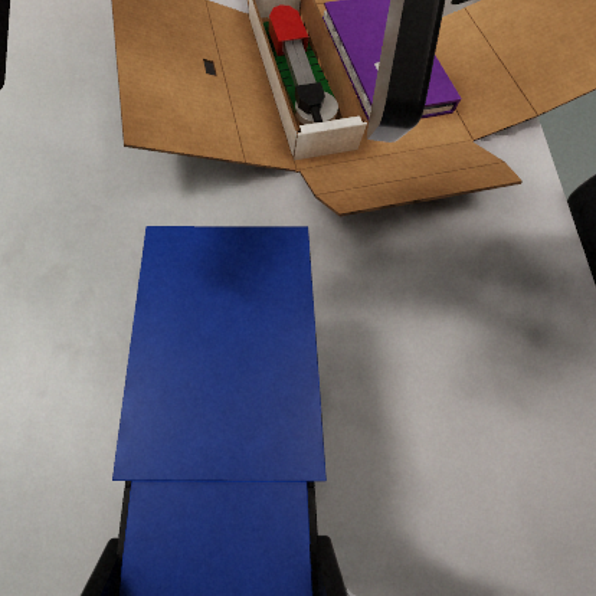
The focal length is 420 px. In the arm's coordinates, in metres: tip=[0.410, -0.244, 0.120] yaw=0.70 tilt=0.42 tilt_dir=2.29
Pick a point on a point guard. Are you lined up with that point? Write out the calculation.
Point guard: at (280, 23)
Going straight down, the gripper lands at: (233, 517)
Gap right in the picture: about 0.040 m
Gap up in the picture: about 0.389 m
Picture right, in the arm's axes = (cos(yaw), sin(yaw)) = (cos(0.70), sin(0.70)) = (0.765, 0.644)
Picture up, in the arm's axes = (-sin(yaw), cos(yaw)) = (-0.644, 0.765)
Move = gap right * picture right + gap up * picture up = 0.040 * (0.765, 0.644) + 0.389 * (-0.644, 0.765) = (-0.220, 0.323) m
New position = tip + move = (0.410, -0.244) + (-0.220, 0.323) = (0.190, 0.079) m
Length of the move = sqrt((-0.220)^2 + 0.323^2) = 0.391 m
Lined up (within 0.02 m)? 0.391 >= 0.02, so no
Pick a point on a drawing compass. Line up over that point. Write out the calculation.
Drawing compass: at (301, 71)
Going straight down, the gripper lands at: (233, 517)
Gap right in the picture: about 0.056 m
Gap up in the picture: about 0.332 m
Picture right, in the arm's axes = (cos(yaw), sin(yaw)) = (cos(0.70), sin(0.70)) = (0.765, 0.644)
Picture up, in the arm's axes = (-sin(yaw), cos(yaw)) = (-0.644, 0.765)
Move = gap right * picture right + gap up * picture up = 0.056 * (0.765, 0.644) + 0.332 * (-0.644, 0.765) = (-0.171, 0.290) m
New position = tip + move = (0.410, -0.244) + (-0.171, 0.290) = (0.239, 0.046) m
Length of the move = sqrt((-0.171)^2 + 0.290^2) = 0.337 m
Lined up before the move (within 0.02 m)? 0.337 >= 0.02, so no
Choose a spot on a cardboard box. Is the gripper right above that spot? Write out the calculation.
Cardboard box: at (341, 131)
Going straight down, the gripper lands at: (233, 517)
Gap right in the picture: about 0.082 m
Gap up in the picture: about 0.256 m
Picture right, in the arm's axes = (cos(yaw), sin(yaw)) = (cos(0.70), sin(0.70)) = (0.765, 0.644)
Picture up, in the arm's axes = (-sin(yaw), cos(yaw)) = (-0.644, 0.765)
Move = gap right * picture right + gap up * picture up = 0.082 * (0.765, 0.644) + 0.256 * (-0.644, 0.765) = (-0.102, 0.249) m
New position = tip + move = (0.410, -0.244) + (-0.102, 0.249) = (0.308, 0.005) m
Length of the move = sqrt((-0.102)^2 + 0.249^2) = 0.269 m
Lined up (within 0.02 m)? 0.269 >= 0.02, so no
